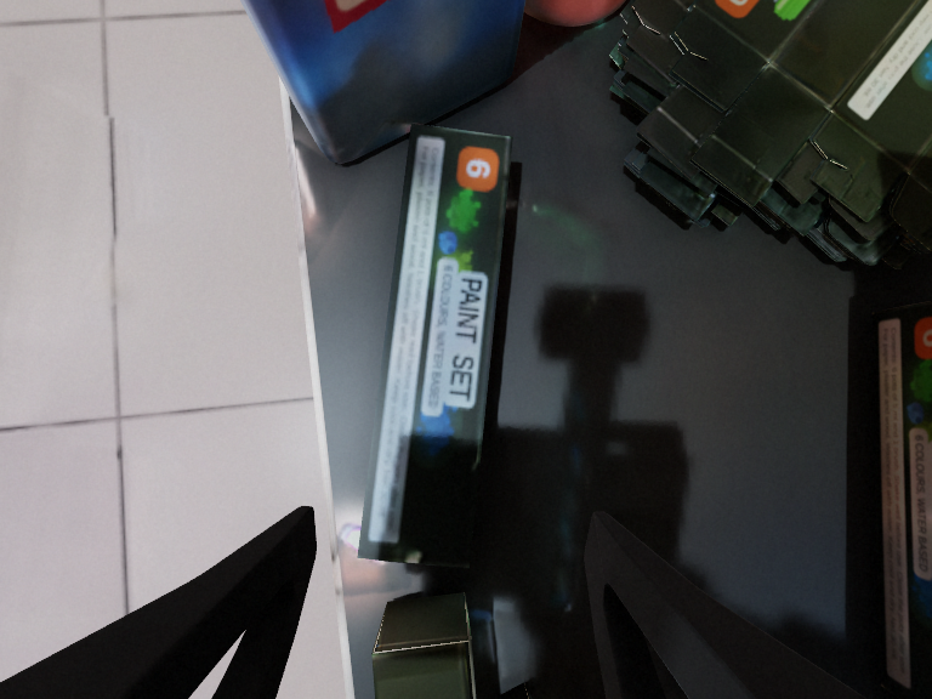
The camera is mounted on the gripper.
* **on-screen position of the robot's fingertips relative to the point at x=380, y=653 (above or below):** Above.
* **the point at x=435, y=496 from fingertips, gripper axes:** Left by 1 cm, then down by 4 cm, then forward by 6 cm.
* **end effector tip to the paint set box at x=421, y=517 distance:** 8 cm.
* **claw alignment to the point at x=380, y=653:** Left by 3 cm, then down by 8 cm.
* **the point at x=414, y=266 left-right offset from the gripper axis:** Left by 2 cm.
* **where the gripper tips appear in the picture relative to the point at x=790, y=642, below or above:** Above.
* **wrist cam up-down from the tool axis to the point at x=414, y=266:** Up by 4 cm.
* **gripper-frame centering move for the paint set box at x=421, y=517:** Left by 1 cm, then down by 5 cm.
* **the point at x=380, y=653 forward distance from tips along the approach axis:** 3 cm.
